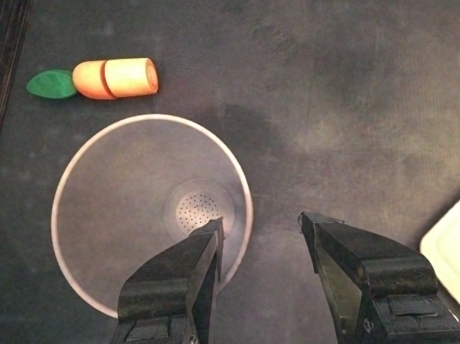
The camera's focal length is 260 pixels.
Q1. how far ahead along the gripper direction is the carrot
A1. 146 mm or so.

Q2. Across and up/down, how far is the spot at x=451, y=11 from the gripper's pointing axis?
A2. To center the spot at x=451, y=11 on the tool axis, the gripper moves 205 mm to the right and 127 mm up.

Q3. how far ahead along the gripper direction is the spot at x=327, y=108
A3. 143 mm or so.

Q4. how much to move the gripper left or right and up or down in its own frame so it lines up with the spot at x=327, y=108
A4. Go 74 mm to the right and 37 mm up.

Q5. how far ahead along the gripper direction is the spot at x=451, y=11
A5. 188 mm or so.

